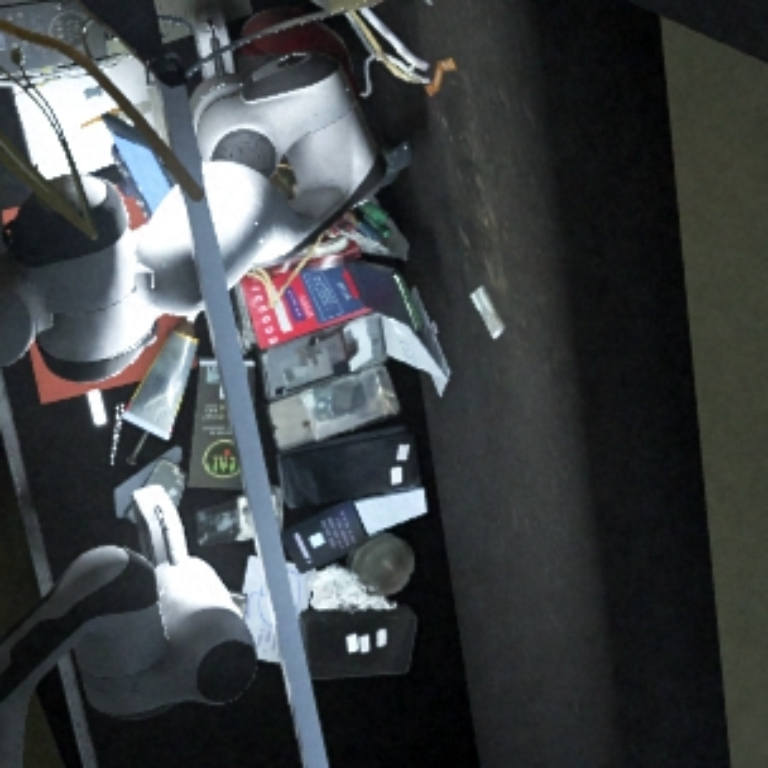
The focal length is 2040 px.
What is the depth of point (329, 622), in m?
2.754
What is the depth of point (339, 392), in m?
2.663
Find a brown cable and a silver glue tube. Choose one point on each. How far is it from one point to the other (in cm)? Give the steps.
Brown cable: pixel (107, 82), depth ≈ 184.6 cm
Silver glue tube: pixel (165, 387), depth ≈ 258.2 cm
Gap across the image ≈ 31.3 cm
Depth gap = 258.2 − 184.6 = 73.6 cm
Total distance = √(gap across the image² + depth gap²) = √(31.3² + 73.6²) = 80.0 cm
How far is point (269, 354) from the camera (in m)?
2.614
